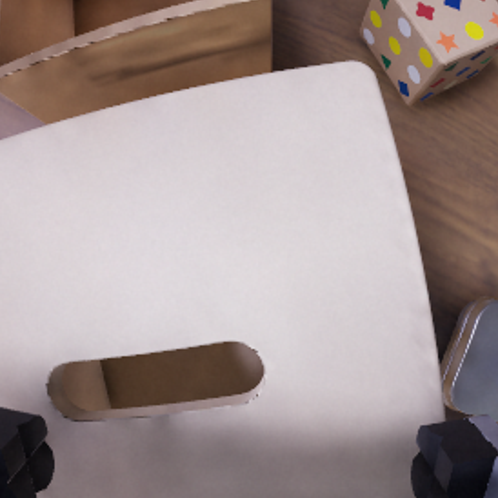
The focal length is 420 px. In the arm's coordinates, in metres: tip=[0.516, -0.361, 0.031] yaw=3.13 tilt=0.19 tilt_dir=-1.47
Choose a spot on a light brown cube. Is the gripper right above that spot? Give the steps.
Light brown cube: pixel (442, 2)
Spot straight below the gripper: (235, 421)
Gap right in the image ≈ 0.091 m
Gap up in the image ≈ 0.162 m
Image right, in the arm's axes = (cos(yaw), sin(yaw)) = (cos(3.13), sin(3.13)) = (-1.000, 0.012)
Image up, in the arm's axes = (-sin(yaw), cos(yaw)) = (-0.012, -1.000)
Move = gap right × image right + gap up × image up = 0.091 × (-1.000, 0.012) + 0.162 × (-0.012, -1.000) = (-0.093, -0.161) m
New position = tip + move = (0.516, -0.361) + (-0.093, -0.161) = (0.423, -0.522) m
Distance to move = √((-0.093)² + (-0.161)²) = 0.186 m
Lined up (within 0.02 m)? 0.186 ≥ 0.02, so no
